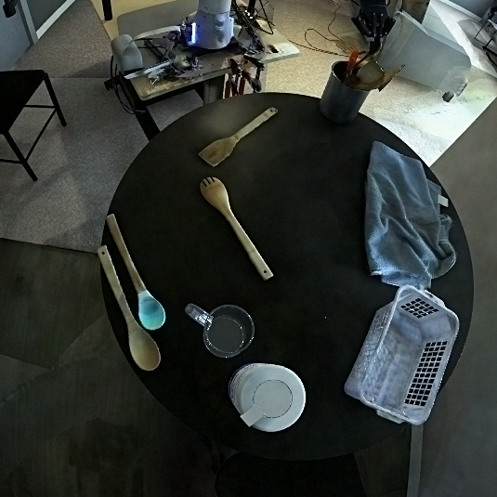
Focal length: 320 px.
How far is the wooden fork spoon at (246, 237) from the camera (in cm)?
80.3
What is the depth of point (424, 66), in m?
2.205
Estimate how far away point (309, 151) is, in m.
0.903
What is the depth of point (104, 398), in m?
1.127
